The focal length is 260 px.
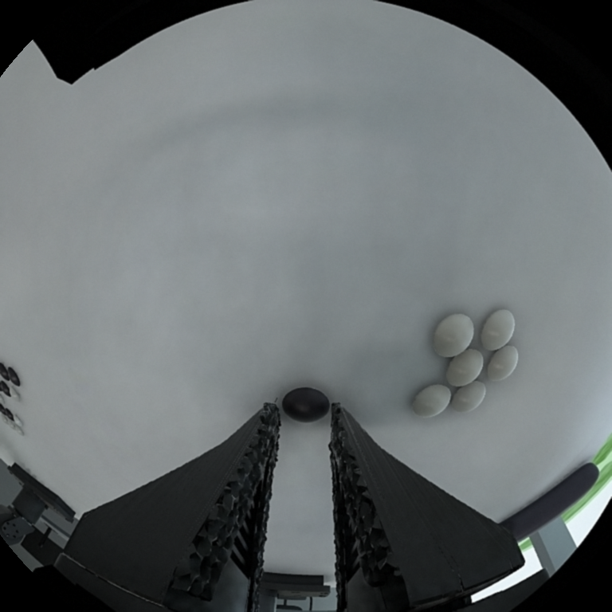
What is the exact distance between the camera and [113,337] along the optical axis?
0.301 feet

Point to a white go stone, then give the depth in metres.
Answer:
(499, 371), 0.085 metres

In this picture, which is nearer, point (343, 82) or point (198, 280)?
point (343, 82)

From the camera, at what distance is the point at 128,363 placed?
9.6 cm

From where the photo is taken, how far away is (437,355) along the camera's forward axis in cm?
8.9

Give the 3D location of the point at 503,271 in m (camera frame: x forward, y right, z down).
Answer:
(0.076, 0.071, -0.013)

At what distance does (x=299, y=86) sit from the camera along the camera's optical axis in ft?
0.195

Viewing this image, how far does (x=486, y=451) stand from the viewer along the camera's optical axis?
11.1 cm

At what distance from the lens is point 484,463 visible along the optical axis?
11.5 cm

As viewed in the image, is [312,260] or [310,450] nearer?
[312,260]

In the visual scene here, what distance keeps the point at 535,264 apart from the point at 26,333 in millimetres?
266

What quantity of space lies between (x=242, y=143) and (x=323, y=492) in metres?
0.166

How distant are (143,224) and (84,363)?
84 mm

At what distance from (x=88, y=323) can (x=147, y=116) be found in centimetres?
9.0

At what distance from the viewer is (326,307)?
0.083m

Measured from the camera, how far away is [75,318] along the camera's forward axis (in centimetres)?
9.0

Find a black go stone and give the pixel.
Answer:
(308, 407)

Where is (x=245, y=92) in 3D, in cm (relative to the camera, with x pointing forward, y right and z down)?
(6.0, -1.8, -6.5)

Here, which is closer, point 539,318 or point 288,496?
point 539,318
